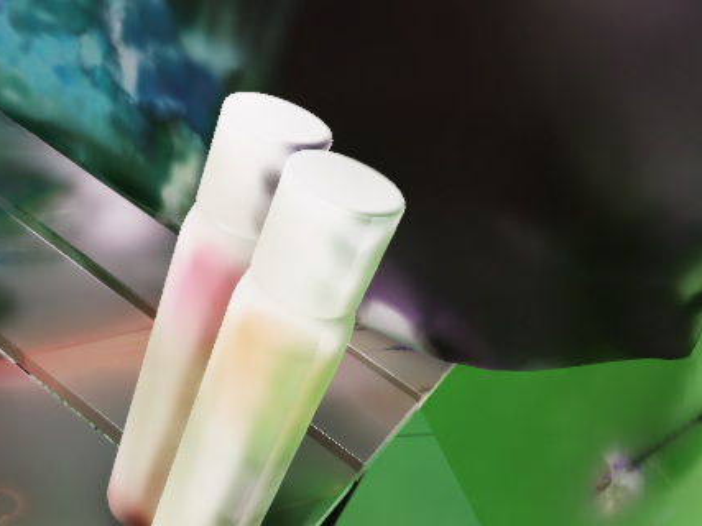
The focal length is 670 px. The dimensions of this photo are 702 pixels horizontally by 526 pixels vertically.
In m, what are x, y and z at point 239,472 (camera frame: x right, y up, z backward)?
(-0.029, -0.055, -0.176)

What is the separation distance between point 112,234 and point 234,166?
226mm

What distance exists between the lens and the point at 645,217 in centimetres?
35.4

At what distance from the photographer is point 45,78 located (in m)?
0.390

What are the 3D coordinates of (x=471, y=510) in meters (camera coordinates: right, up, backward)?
(0.179, -0.370, -1.003)

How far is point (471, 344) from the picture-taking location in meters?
0.374

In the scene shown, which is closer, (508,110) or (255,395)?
(255,395)

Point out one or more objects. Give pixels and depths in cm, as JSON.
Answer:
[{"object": "slim cosmetic bottle", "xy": [252, 431], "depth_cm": 16.8}]

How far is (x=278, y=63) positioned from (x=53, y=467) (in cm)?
20.6

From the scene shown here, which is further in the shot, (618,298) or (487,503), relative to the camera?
(487,503)

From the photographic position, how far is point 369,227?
13.9 centimetres

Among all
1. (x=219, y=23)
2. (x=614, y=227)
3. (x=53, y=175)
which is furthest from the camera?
(x=53, y=175)

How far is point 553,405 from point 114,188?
67.1 centimetres

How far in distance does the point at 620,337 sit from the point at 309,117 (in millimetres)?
326

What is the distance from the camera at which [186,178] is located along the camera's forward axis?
37.1cm

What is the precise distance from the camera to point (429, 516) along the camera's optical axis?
3.165 feet

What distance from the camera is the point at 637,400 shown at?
77.2 centimetres

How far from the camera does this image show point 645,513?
0.748 meters
